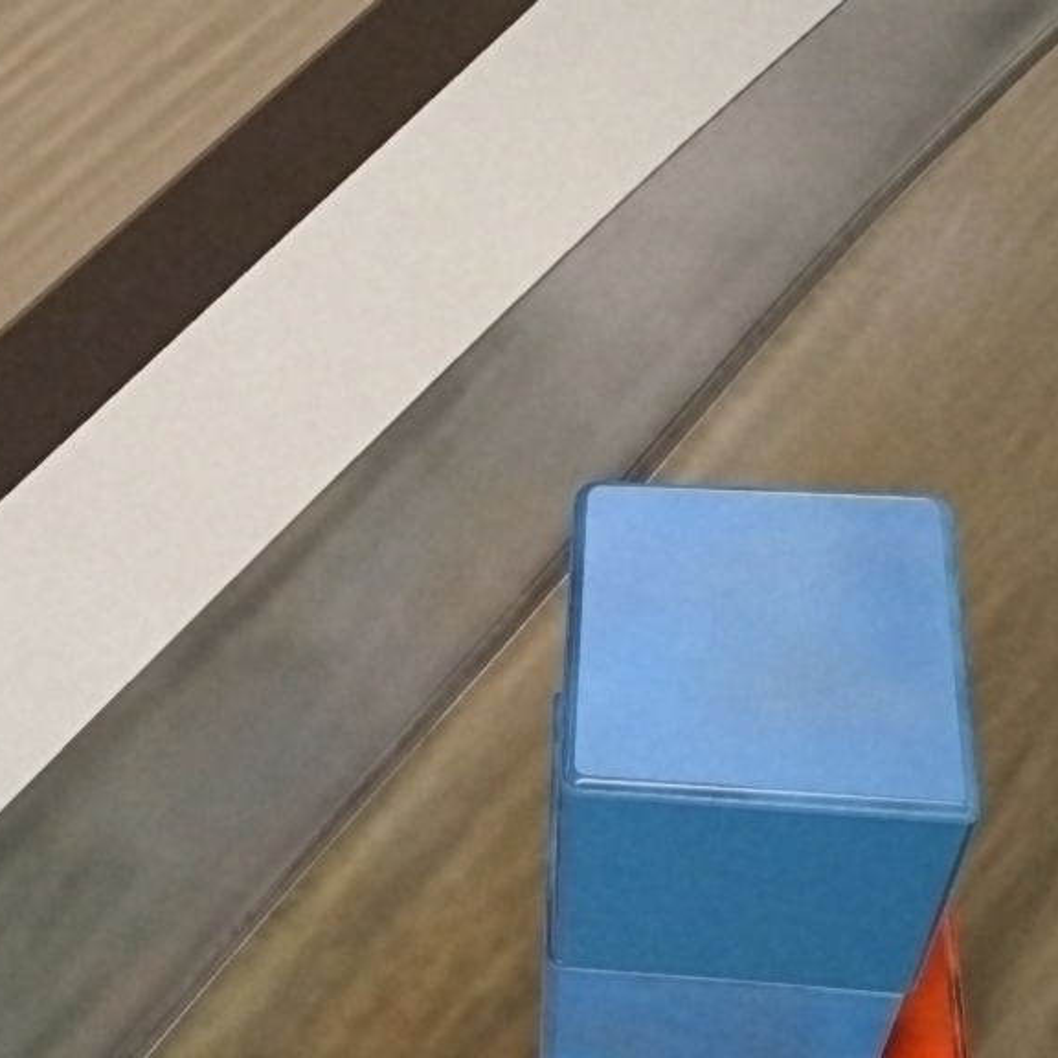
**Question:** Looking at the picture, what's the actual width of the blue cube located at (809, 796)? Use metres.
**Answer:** 0.029

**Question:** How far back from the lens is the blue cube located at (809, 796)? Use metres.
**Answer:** 0.139

